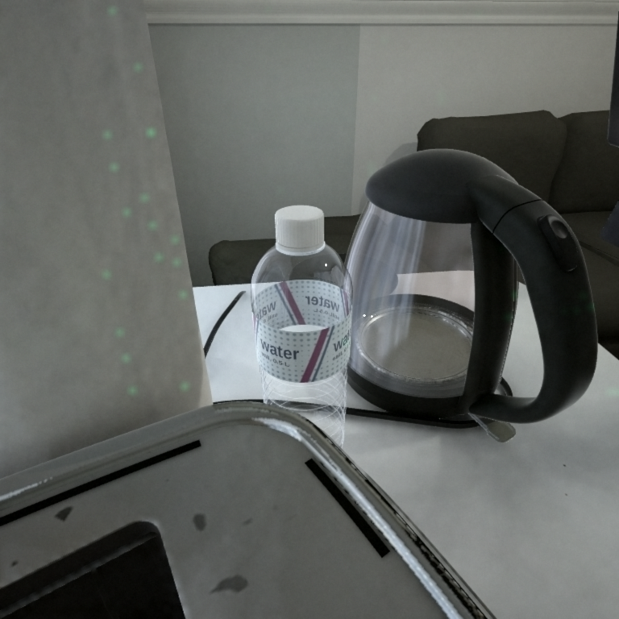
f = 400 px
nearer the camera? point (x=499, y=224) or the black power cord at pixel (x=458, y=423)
Pretty sure it's point (x=499, y=224).

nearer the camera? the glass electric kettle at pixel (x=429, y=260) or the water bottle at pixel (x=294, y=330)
Pretty sure it's the water bottle.

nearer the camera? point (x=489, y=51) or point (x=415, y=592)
Pretty sure it's point (x=415, y=592).

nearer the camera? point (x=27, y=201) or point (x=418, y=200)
Pretty sure it's point (x=27, y=201).

